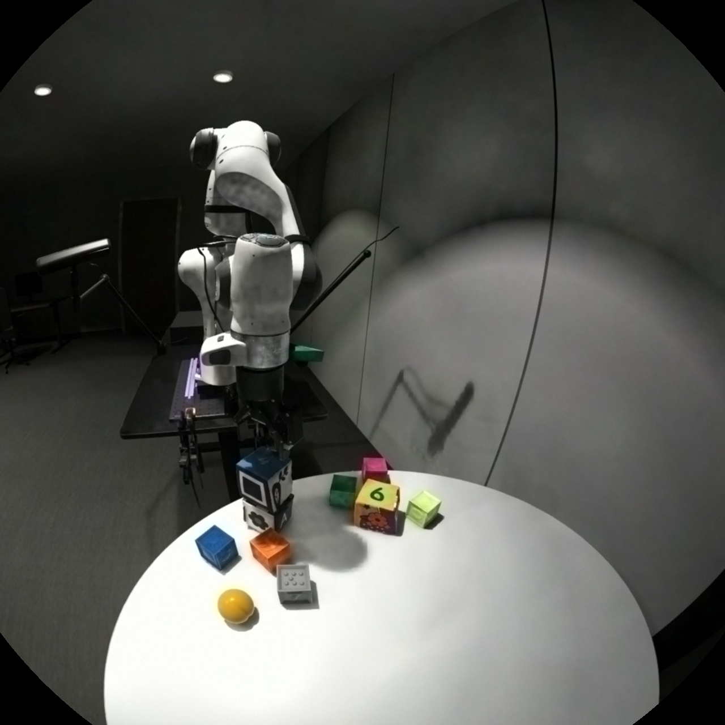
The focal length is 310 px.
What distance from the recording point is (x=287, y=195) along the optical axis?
0.506m

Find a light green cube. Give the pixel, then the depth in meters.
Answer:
(419, 514), 0.607 meters

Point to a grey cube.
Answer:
(299, 581)

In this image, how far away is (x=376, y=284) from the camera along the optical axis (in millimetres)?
1941

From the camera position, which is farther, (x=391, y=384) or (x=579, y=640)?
(x=391, y=384)

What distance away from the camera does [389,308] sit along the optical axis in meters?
1.817

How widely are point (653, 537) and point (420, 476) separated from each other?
30.67 inches

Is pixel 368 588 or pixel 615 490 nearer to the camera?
pixel 368 588

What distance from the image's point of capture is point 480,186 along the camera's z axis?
1086mm

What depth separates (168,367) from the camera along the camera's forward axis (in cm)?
103.7

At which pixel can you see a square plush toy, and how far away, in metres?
(257, 481), 0.497 metres

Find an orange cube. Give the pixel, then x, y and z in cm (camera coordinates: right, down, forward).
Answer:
(271, 553), at (-15.8, 33.3, 45.6)

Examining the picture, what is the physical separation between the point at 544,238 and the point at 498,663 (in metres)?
1.145

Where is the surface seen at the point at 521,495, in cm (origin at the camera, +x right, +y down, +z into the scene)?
(61.5, 51.4, 101.8)

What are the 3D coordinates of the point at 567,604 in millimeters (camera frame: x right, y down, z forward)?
(401, 473, 384)

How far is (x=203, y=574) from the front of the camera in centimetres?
42.3

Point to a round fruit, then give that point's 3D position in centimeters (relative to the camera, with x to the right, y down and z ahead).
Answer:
(243,605), at (-18.1, 37.1, 34.9)

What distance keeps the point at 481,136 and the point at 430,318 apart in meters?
0.897

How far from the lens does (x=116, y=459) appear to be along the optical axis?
154.8 cm

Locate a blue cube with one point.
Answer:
[215,543]

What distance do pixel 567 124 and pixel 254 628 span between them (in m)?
1.534

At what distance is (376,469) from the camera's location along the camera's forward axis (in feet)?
2.358
